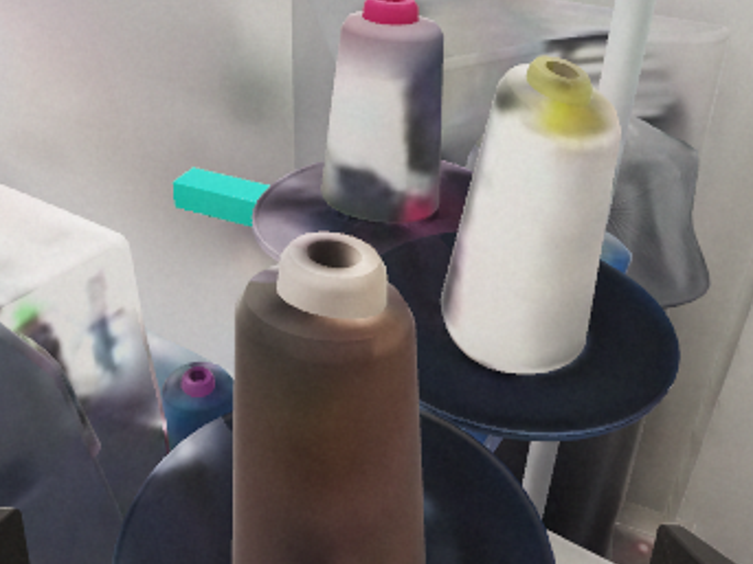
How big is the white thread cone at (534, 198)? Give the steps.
Physical size ≈ 12.8 cm
Opposite edges: (504, 370), (559, 57)
Size in pixels = sqrt((559 - 504)^2 + (370 - 57)^2) = 318 px
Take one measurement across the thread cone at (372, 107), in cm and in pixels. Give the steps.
Physical size ≈ 5.9 cm
Opposite edges: (331, 104), (440, 112)
Size in pixels = sqrt((440 - 331)^2 + (112 - 104)^2) = 109 px
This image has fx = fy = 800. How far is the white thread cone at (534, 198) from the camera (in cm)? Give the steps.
Depth = focal length * physical size / size in pixels = 800 * 12.8 / 318 = 32.2 cm
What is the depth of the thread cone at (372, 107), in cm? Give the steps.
Depth = focal length * physical size / size in pixels = 800 * 5.9 / 109 = 43.3 cm
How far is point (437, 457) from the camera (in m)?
0.288
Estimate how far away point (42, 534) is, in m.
0.390
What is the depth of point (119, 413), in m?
0.498
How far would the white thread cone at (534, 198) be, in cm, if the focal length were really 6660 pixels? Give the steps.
Depth = focal length * physical size / size in pixels = 6660 * 12.8 / 318 = 268.1 cm
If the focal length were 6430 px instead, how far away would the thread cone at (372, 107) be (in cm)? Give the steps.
Depth = focal length * physical size / size in pixels = 6430 * 5.9 / 109 = 348.0 cm
